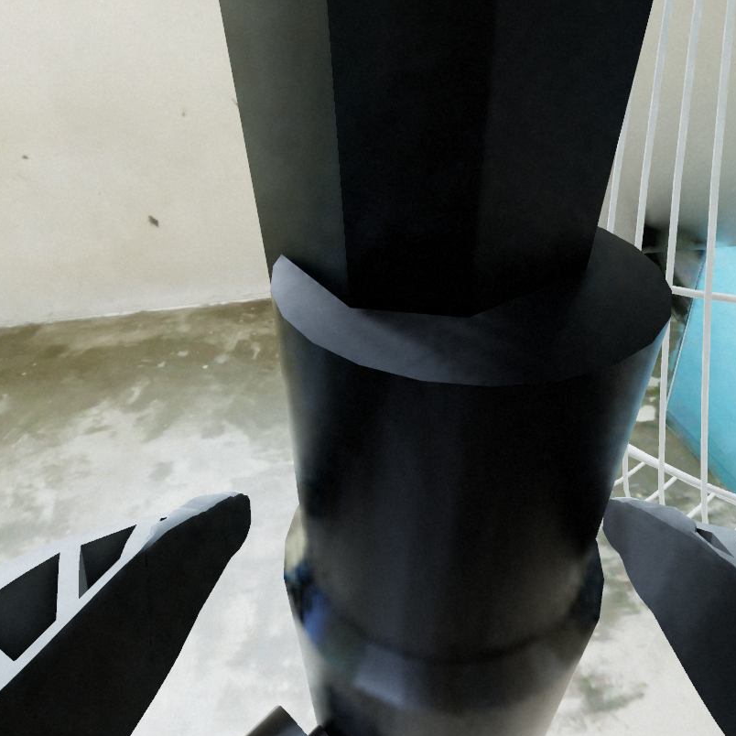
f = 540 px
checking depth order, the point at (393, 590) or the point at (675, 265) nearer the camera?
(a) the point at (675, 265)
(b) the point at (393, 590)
b
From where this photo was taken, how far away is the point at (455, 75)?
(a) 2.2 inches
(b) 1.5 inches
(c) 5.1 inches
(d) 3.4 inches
b
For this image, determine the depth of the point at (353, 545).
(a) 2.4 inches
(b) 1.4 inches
a
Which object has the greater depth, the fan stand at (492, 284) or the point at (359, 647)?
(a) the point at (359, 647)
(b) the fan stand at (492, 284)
a
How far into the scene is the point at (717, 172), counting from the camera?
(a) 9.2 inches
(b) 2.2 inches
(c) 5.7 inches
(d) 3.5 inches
d
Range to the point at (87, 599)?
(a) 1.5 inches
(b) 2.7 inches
b
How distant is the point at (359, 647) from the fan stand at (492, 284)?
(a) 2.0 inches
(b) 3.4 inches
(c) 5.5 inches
a
